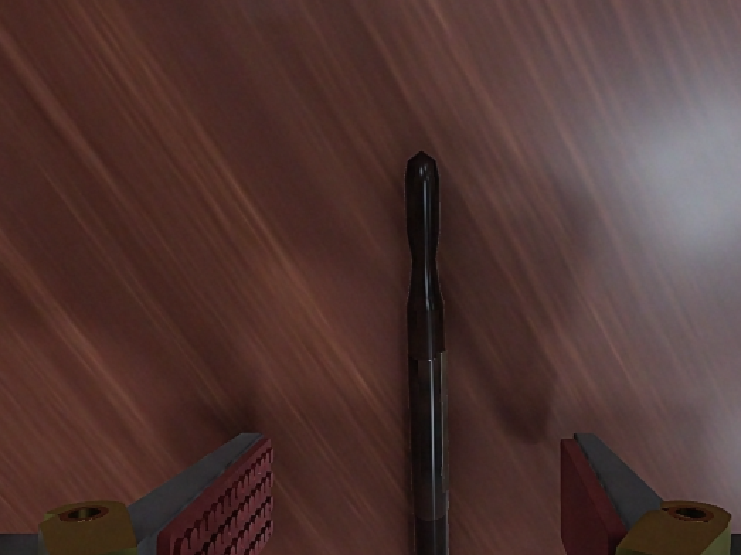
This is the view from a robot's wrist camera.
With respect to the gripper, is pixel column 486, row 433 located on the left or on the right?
Right, as far as I can tell.

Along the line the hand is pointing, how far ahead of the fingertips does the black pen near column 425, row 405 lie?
That'd be 0.006 m.

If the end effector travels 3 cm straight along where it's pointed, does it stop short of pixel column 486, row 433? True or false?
false

